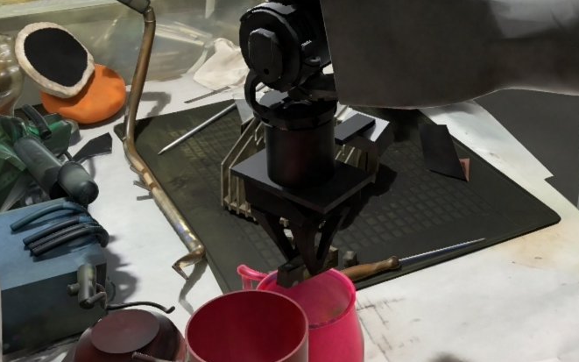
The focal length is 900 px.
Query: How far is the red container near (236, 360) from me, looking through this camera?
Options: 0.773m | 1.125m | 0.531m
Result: 0.773m
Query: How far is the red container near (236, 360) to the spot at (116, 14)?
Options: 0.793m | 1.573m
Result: 0.793m
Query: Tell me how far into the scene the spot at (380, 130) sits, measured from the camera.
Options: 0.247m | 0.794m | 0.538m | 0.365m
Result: 0.794m
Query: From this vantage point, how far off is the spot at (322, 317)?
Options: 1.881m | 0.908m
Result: 0.908m
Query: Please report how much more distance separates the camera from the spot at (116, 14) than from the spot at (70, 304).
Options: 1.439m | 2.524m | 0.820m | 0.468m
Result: 0.468m
